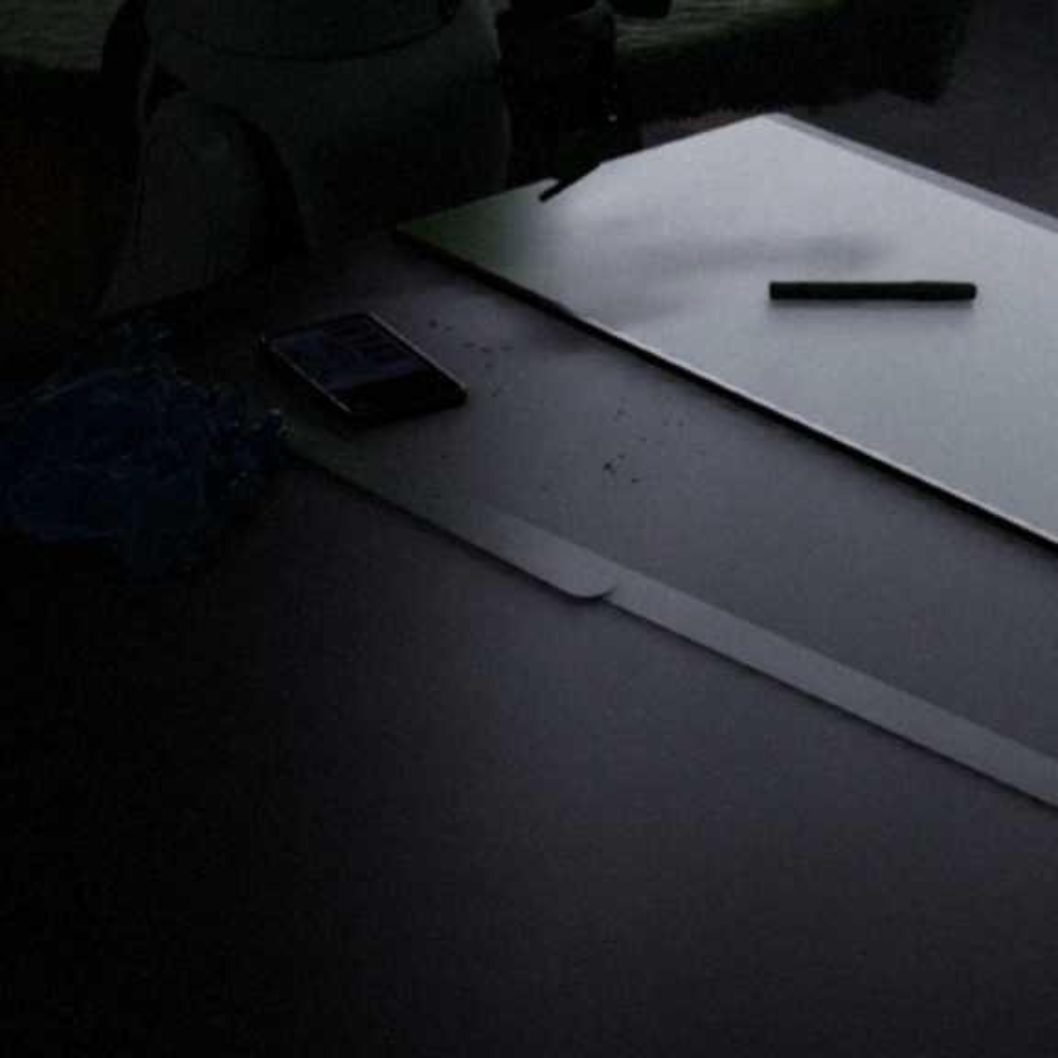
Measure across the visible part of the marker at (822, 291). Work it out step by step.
Actual size: about 9.1 cm
Opposite edges: (770, 291), (912, 291)
Size in pixels = 912 - 770 = 142 px
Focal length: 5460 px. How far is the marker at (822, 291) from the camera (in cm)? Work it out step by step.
Depth = focal length * actual size / size in pixels = 5460 * 9.1 / 142 = 349.9 cm
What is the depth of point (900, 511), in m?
3.15
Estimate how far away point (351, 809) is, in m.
2.85
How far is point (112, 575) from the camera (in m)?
3.15
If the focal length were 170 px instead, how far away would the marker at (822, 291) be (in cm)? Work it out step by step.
Depth = focal length * actual size / size in pixels = 170 * 9.1 / 142 = 10.9 cm
